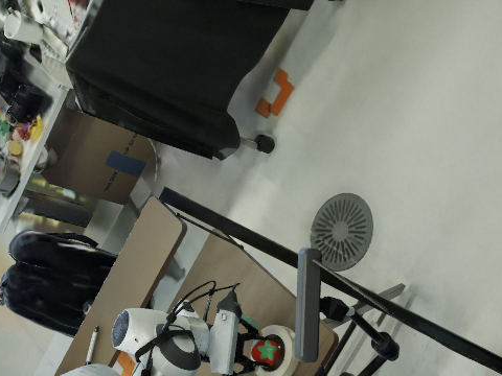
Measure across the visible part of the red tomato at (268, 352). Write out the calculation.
True size ≈ 5.2 cm
Endpoints: (253, 347), (278, 355)
Size in pixels = √((278 - 253)² + (355 - 347)²) = 26 px
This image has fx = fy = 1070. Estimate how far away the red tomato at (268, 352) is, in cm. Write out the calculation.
Distance = focal length × true size / size in pixels = 1070 × 5.2 / 26 = 214.0 cm
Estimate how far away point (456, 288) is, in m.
2.751
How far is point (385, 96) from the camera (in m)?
3.066
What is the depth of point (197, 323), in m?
2.012
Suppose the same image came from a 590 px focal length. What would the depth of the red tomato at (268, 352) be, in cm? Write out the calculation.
Distance = focal length × true size / size in pixels = 590 × 5.2 / 26 = 118.0 cm
